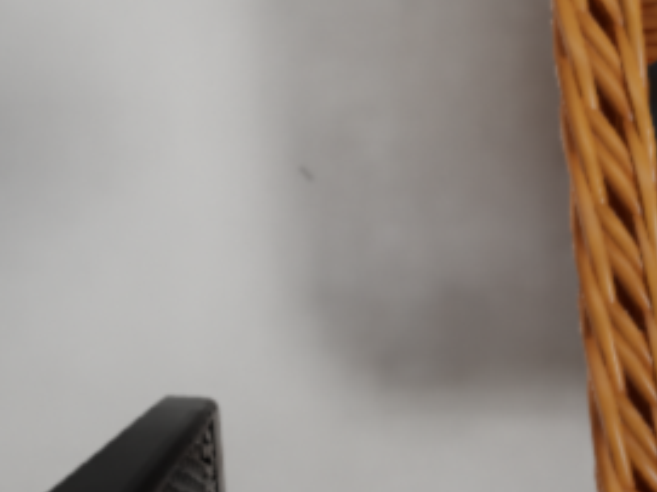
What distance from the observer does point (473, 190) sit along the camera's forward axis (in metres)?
0.258

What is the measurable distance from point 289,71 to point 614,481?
0.125 meters

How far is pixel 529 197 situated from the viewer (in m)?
0.259

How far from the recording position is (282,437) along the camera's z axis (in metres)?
0.257

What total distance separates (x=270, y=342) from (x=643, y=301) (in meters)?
0.107

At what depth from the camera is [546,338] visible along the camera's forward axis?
261mm

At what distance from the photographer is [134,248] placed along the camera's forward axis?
0.253 metres

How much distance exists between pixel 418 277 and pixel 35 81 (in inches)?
3.75

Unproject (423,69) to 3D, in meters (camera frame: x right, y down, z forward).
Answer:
(0.022, -0.042, 0.256)

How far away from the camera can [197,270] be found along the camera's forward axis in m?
0.254

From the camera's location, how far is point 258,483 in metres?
0.257

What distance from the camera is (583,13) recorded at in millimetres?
168

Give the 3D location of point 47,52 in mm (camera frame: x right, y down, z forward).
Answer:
(-61, -43, 250)

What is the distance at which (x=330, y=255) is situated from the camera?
25.6 cm

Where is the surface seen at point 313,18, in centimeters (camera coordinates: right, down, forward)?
(-0.3, -5.3, 25.4)
